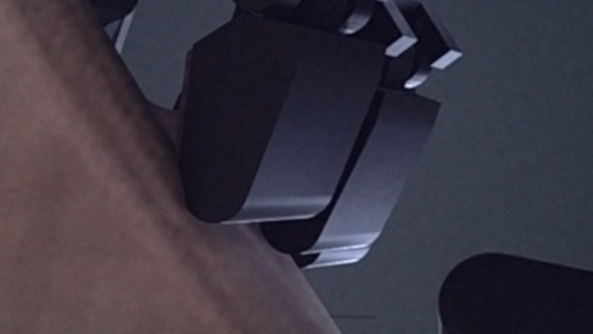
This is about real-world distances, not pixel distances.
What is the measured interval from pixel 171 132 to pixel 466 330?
0.074 metres

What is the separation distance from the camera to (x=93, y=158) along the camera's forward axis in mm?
149

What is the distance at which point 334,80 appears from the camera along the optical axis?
0.157 m

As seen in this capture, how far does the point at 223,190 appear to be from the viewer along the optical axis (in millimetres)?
153

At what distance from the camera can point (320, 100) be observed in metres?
0.156

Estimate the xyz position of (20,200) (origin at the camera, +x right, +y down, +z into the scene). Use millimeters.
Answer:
(-42, 5, 151)

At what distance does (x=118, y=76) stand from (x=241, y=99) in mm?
19

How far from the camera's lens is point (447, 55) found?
196 mm

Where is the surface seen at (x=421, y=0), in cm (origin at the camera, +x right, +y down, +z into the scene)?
(2.4, -3.3, 19.9)

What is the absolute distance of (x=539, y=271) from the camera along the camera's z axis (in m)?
0.139

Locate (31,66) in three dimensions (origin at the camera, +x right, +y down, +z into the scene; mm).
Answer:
(-38, -14, 142)

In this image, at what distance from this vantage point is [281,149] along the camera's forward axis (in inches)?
6.01

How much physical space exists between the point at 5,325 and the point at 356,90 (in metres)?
0.068

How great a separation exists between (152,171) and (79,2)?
0.090ft

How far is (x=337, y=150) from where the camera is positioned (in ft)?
0.548

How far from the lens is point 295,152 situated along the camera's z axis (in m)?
0.156
